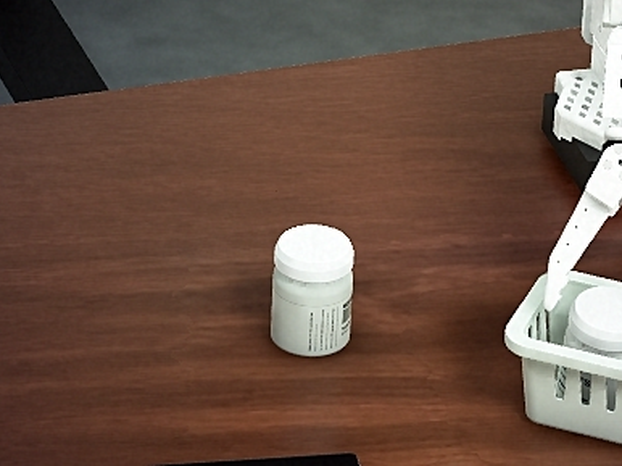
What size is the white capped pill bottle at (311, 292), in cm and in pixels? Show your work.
Actual span: about 6.9 cm
Opposite edges: (309, 356), (315, 225)
Span in pixels = sqrt((315 - 309)^2 + (356 - 225)^2) = 131 px
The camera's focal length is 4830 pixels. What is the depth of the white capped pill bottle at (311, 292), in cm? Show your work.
Depth = focal length * actual span / span in pixels = 4830 * 6.9 / 131 = 254.4 cm
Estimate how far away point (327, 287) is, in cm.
252.6
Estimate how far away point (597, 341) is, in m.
2.470
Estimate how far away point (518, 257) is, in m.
2.644
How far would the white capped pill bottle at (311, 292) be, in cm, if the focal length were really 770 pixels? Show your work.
Depth = focal length * actual span / span in pixels = 770 * 6.9 / 131 = 40.6 cm
